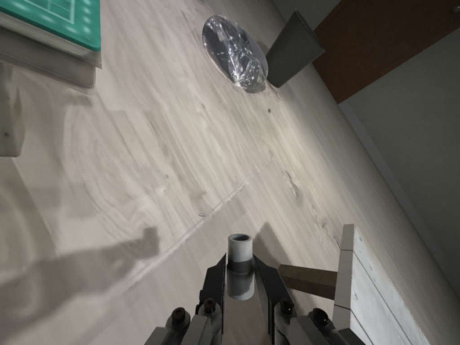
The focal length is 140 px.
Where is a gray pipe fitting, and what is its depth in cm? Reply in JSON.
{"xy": [243, 267], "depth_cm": 11.1}
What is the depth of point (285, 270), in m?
0.384
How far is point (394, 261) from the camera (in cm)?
97.7
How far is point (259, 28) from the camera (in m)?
1.172
